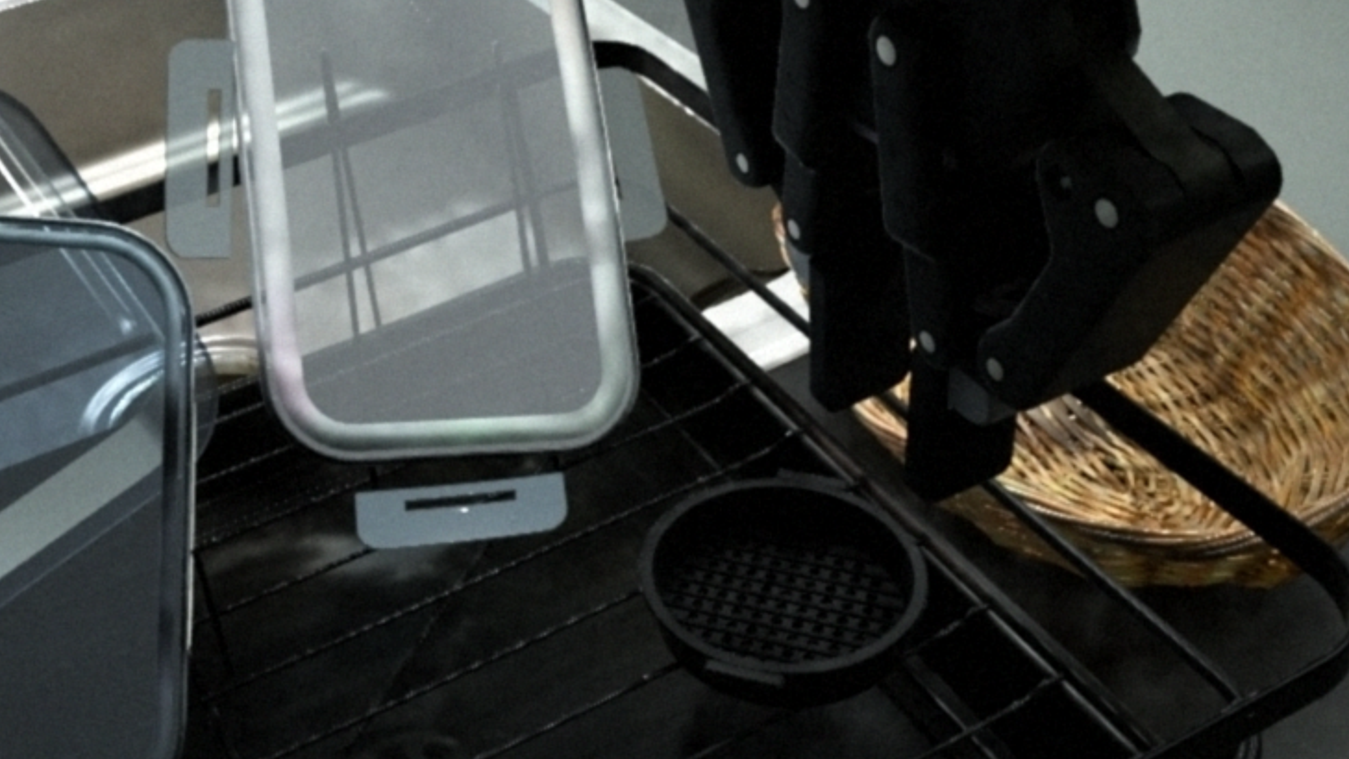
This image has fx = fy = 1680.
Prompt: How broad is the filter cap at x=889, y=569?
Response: 2.7 inches

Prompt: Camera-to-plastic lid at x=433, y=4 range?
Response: 20.0 inches

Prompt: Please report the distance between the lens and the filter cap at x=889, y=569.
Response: 17.0 inches

